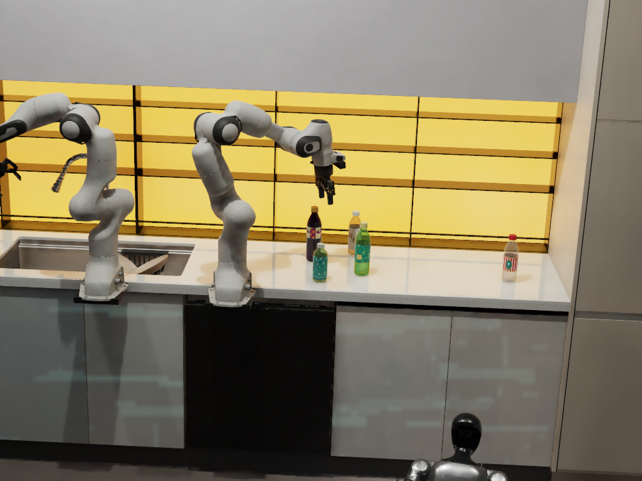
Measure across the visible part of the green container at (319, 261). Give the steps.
Real span ≈ 13.9 cm
Edges: (319, 282), (320, 248)
Apparent span = √((320 - 319)² + (282 - 248)²) = 34 px
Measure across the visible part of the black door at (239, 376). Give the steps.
Real span ≈ 58.8 cm
Edges: (185, 374), (331, 380)
Apparent span = √((331 - 185)² + (380 - 374)²) = 146 px
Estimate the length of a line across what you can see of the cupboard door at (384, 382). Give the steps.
Real span ≈ 45.3 cm
Edges: (333, 380), (446, 385)
Apparent span = √((446 - 333)² + (385 - 380)²) = 113 px
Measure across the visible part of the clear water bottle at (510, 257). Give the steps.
Real span ≈ 19.9 cm
Edges: (508, 282), (513, 234)
Apparent span = √((513 - 508)² + (282 - 234)²) = 48 px
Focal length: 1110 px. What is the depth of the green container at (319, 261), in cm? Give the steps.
Distance from the camera = focal length × real span / apparent span = 1110 × 13.9 / 34 = 453.8 cm
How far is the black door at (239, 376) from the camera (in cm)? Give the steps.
Distance from the camera = focal length × real span / apparent span = 1110 × 58.8 / 146 = 447.0 cm
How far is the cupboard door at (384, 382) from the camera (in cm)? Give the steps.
Distance from the camera = focal length × real span / apparent span = 1110 × 45.3 / 113 = 445.0 cm
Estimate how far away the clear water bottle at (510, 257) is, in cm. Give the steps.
Distance from the camera = focal length × real span / apparent span = 1110 × 19.9 / 48 = 460.2 cm
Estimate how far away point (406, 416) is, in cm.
450.5
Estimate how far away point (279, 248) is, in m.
4.795
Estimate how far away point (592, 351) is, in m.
4.362
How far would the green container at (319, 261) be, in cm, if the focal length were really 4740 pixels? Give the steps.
Distance from the camera = focal length × real span / apparent span = 4740 × 13.9 / 34 = 1937.8 cm
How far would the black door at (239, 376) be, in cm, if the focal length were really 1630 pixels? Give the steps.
Distance from the camera = focal length × real span / apparent span = 1630 × 58.8 / 146 = 656.5 cm
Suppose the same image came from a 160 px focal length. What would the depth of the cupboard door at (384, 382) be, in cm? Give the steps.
Distance from the camera = focal length × real span / apparent span = 160 × 45.3 / 113 = 64.1 cm
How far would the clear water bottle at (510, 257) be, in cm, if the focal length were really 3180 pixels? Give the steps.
Distance from the camera = focal length × real span / apparent span = 3180 × 19.9 / 48 = 1318.4 cm
